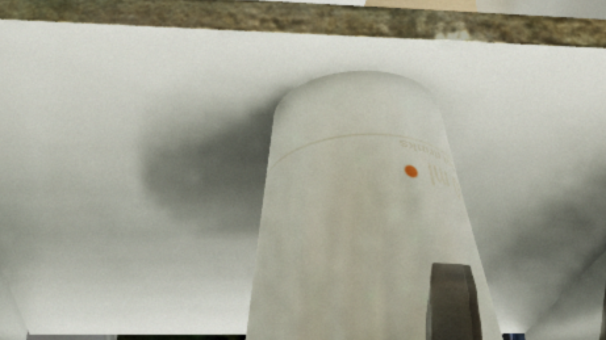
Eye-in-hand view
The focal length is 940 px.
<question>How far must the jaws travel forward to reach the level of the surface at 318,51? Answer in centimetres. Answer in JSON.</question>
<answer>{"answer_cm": 14}</answer>
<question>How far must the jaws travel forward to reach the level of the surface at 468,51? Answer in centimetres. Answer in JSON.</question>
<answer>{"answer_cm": 15}</answer>
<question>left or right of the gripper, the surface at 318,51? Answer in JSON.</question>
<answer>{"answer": "left"}</answer>
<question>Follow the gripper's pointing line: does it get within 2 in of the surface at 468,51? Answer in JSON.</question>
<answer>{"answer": true}</answer>
